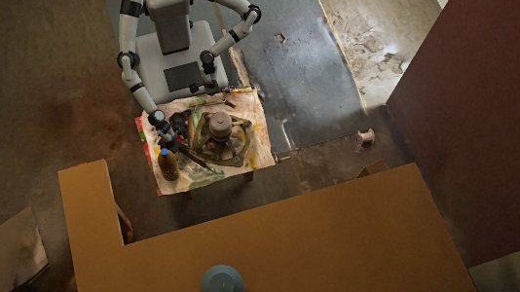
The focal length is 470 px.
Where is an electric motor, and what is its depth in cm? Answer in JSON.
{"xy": [210, 131], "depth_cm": 223.1}
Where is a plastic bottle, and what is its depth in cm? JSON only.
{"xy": [170, 168], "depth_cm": 213.8}
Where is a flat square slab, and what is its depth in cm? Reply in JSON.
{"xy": [17, 267], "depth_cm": 245.2}
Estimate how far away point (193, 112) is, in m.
2.42
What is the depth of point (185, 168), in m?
2.32
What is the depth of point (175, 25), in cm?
230.6
